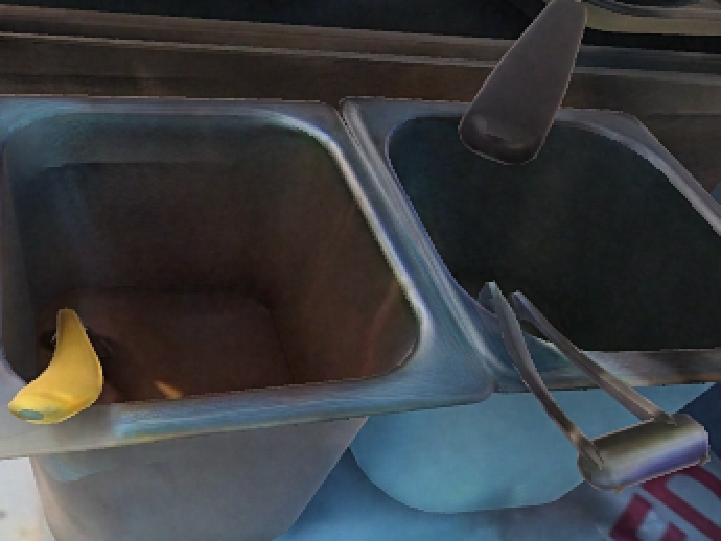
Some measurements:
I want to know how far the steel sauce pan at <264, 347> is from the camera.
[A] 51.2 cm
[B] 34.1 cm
B
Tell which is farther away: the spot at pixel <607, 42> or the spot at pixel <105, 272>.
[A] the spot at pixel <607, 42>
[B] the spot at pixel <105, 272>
A
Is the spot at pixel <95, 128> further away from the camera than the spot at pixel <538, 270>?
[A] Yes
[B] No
B
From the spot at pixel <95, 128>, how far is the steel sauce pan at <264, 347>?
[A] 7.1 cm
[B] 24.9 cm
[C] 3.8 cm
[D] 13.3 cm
D
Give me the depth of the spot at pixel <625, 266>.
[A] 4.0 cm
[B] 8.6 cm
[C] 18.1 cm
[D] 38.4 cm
D
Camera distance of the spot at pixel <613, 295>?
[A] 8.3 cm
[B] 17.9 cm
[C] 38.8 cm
C
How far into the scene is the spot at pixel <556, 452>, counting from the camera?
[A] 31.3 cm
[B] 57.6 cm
A
